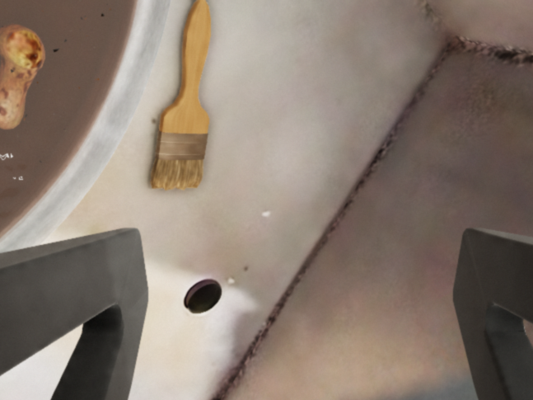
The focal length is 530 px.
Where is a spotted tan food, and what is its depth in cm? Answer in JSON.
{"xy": [27, 50], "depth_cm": 29.0}
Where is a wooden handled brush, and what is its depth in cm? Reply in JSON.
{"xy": [179, 148], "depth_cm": 50.7}
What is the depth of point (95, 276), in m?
0.069
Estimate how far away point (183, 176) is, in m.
0.524
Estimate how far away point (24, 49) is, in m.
0.289
